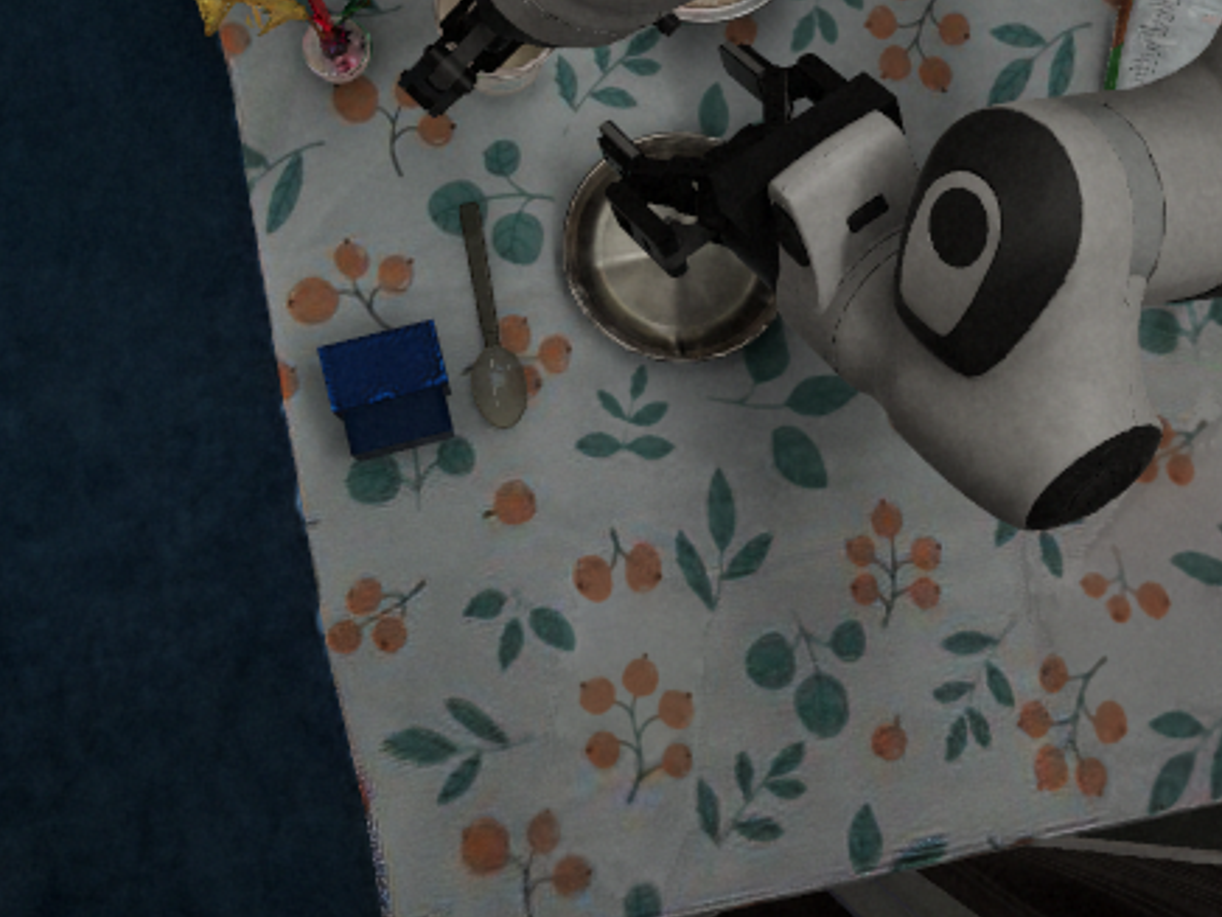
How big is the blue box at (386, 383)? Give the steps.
True size ~ 6.5 cm
Edge pixels: (374, 334), (404, 451)
Apparent size = sqrt((404 - 374)**2 + (451 - 334)**2) = 121 px
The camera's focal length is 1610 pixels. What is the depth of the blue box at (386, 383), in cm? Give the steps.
Distance from the camera = focal length * true size / apparent size = 1610 * 6.5 / 121 = 86.5 cm
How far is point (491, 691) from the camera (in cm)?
89.9
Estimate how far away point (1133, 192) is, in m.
0.636
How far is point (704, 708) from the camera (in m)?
0.911
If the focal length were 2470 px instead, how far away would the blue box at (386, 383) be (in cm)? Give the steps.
Distance from the camera = focal length * true size / apparent size = 2470 * 6.5 / 121 = 132.7 cm
